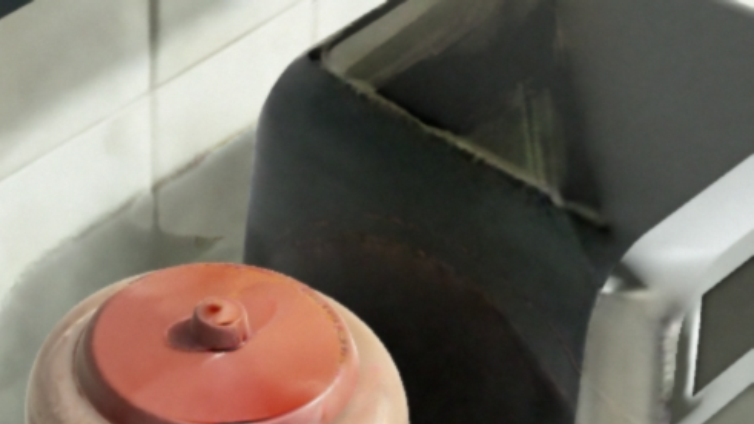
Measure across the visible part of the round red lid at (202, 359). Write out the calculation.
Actual size ≈ 14.2 cm
Edge pixels: (75, 359), (359, 359)
Apparent size = 359 - 75 = 284 px
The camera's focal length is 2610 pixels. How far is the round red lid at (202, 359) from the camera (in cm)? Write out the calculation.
Distance = focal length * actual size / apparent size = 2610 * 14.2 / 284 = 130.5 cm
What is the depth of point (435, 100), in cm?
151.1
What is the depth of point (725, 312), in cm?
145.1
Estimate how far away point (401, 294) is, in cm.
152.6
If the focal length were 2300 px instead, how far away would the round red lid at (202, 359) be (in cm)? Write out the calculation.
Distance = focal length * actual size / apparent size = 2300 * 14.2 / 284 = 115.0 cm
